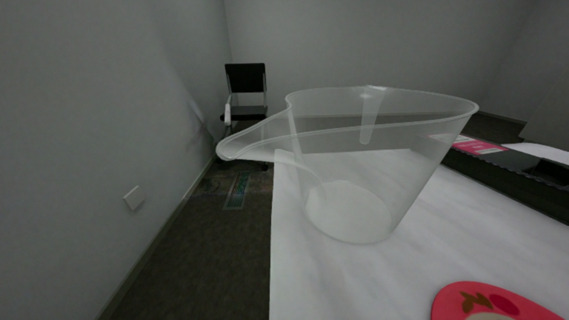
**Which of these two is further from the camera: the measuring cup @ [378, 133], the surface at [559, 213]?**
the surface at [559, 213]

**Which of these two is further from the camera: the surface at [560, 248], the surface at [170, 224]?**
the surface at [170, 224]

**Which of these two is further from the camera: the surface at [481, 229], the surface at [242, 296]?**
the surface at [242, 296]

**Which of these two is further from the camera: the surface at [7, 43], the surface at [82, 287]?**
the surface at [82, 287]

**how far between the measuring cup @ [378, 133] and the surface at [242, 296]
Use centimeters.**
about 92.8 cm

**need distance the surface at [170, 224] to the surface at [560, 248]
Use centimeters.**
about 139.3 cm

**What distance separates the surface at [7, 43] from the surface at [481, 229]? Use centimeters.**
about 107.4 cm

